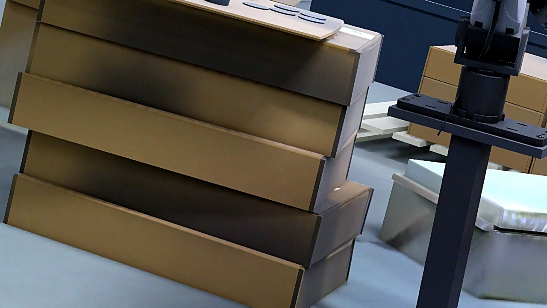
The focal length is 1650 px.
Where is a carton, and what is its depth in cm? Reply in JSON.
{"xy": [236, 156], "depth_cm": 237.6}
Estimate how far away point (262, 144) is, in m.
2.366
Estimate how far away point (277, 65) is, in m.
2.353
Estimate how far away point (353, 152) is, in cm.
378.6
